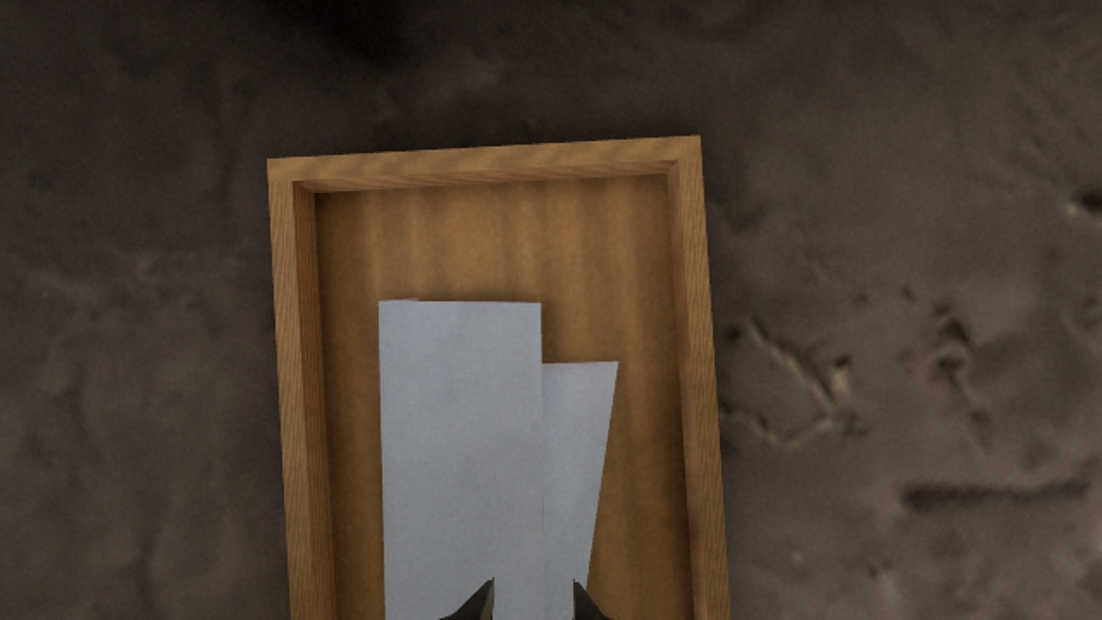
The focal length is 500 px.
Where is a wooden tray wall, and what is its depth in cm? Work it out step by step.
Pixel: (453, 173)
Edge pixels: (268, 177), (700, 153)
Size in pixels = √((700 − 268)² + (177 − 153)²) = 433 px
Physical size ≈ 14.9 cm
Distance from the camera = focal length × physical size / size in pixels = 500 × 14.9 / 433 = 17.2 cm
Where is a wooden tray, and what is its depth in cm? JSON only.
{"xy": [558, 229], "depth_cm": 19.1}
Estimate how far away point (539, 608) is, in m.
0.186
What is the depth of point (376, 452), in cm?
18.9
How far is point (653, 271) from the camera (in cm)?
19.2
